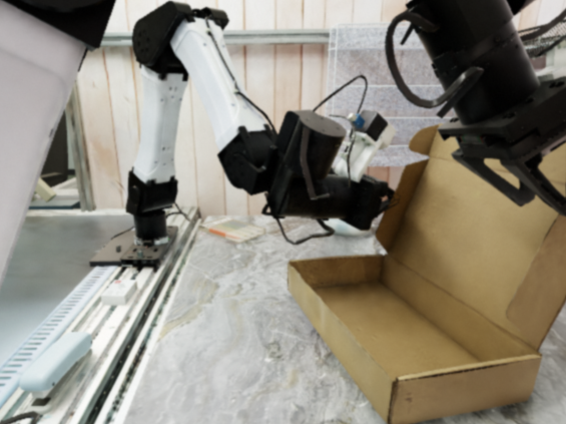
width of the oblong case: 4.6 cm
